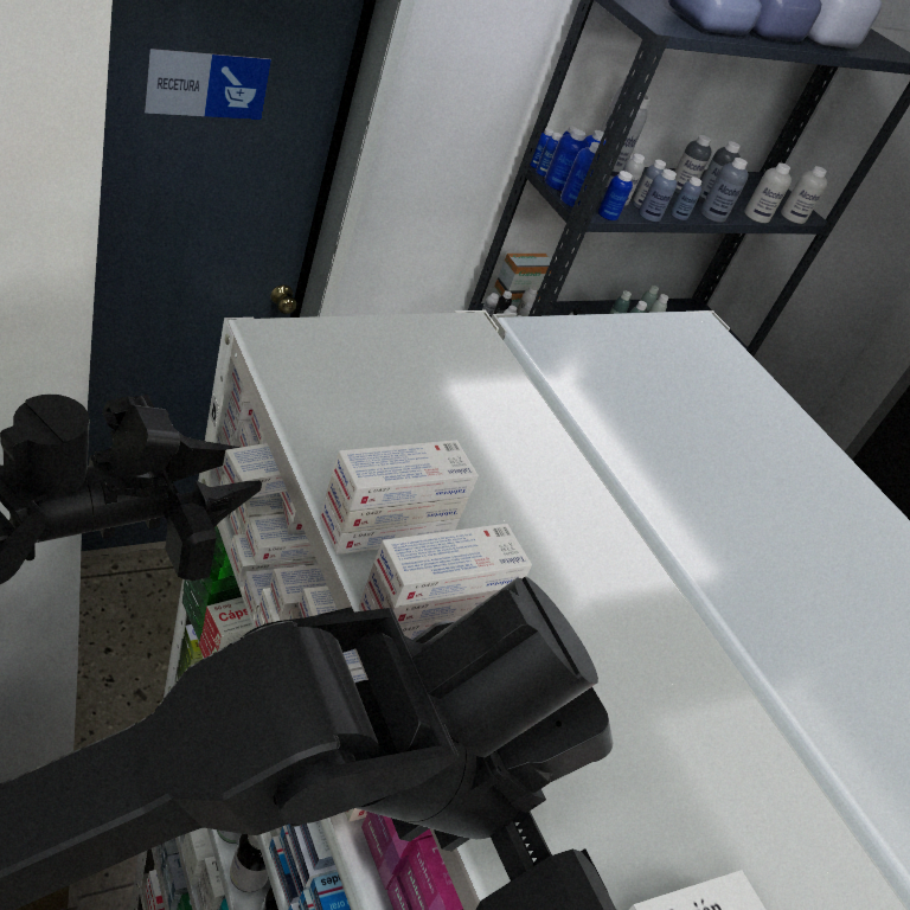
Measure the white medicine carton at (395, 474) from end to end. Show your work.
True span ≈ 11.2 cm
Opposite edges: (336, 481), (472, 466)
Span in pixels = √((472 − 336)² + (481 − 466)²) = 137 px
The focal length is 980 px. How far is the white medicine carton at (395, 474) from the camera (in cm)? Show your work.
Distance from the camera = focal length × true span / span in pixels = 980 × 11.2 / 137 = 80.1 cm
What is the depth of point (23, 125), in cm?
108.9
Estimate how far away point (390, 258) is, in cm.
269.8
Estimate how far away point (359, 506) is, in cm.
76.8
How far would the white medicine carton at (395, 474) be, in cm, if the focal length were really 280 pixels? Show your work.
Distance from the camera = focal length × true span / span in pixels = 280 × 11.2 / 137 = 22.9 cm
